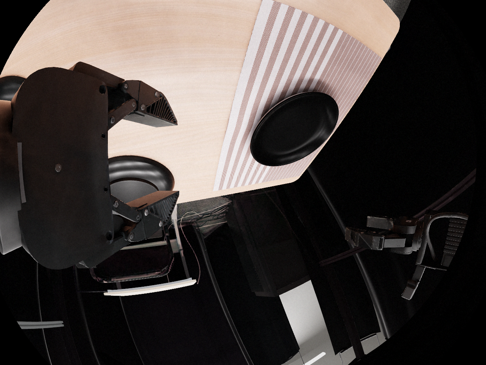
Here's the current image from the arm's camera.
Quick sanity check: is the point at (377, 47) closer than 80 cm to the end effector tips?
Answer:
yes
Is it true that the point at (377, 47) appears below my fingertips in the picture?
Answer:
No.
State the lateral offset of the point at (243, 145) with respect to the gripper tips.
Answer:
6.5 cm to the right, more or less.
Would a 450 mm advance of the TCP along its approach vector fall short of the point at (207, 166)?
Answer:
no
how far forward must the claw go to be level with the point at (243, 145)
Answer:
That'd be 19.8 cm.
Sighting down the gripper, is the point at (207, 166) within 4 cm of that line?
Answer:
yes
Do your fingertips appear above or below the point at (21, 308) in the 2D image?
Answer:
The fingertips appear above the point at (21, 308) in the 2D image.
